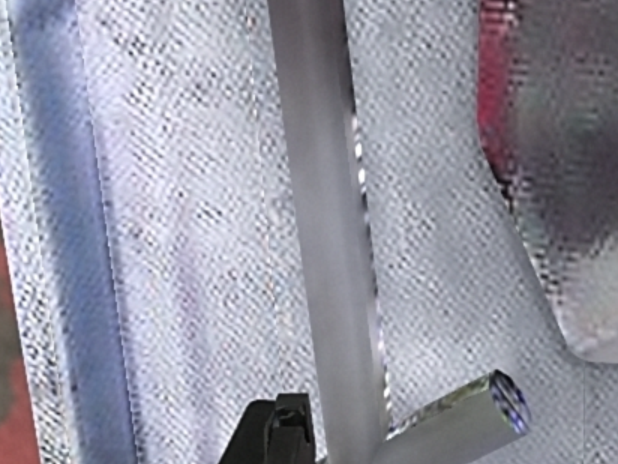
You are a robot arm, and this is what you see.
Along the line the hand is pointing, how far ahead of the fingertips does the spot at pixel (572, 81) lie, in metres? Looks like 0.133 metres.
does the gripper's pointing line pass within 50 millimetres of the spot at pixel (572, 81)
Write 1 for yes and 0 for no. 0
